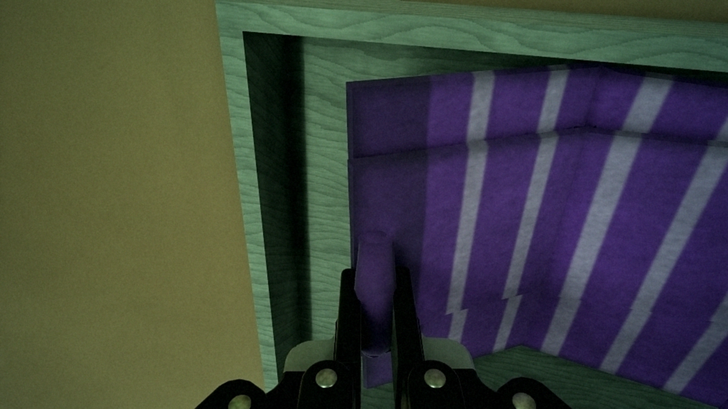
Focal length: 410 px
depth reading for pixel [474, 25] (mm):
112
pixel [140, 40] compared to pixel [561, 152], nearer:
pixel [561, 152]
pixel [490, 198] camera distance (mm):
139
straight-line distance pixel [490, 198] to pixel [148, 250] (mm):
201
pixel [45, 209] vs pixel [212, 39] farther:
pixel [45, 209]
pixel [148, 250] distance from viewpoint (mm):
242
